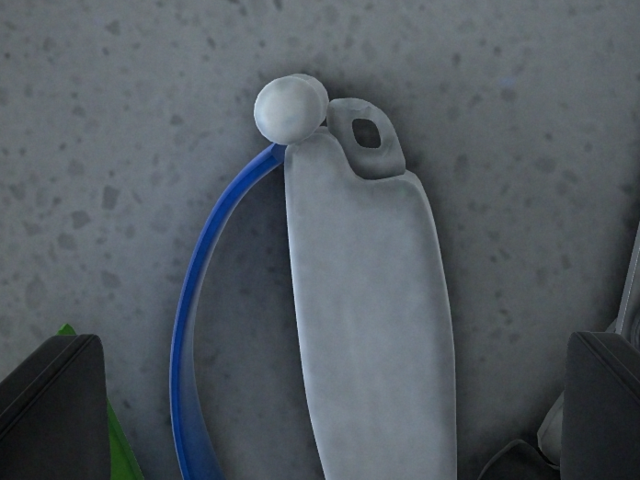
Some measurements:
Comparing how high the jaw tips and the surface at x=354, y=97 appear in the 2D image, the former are lower.
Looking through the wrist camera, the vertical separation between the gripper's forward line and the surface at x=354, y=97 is 3.7cm up.
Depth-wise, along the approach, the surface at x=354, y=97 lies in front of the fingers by 6.9cm.
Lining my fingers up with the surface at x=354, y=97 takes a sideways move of 0.4cm right.
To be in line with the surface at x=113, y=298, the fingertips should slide 4.9cm left.
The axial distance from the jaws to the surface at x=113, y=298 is 7.0cm.
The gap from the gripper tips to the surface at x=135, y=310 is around 8.4cm.
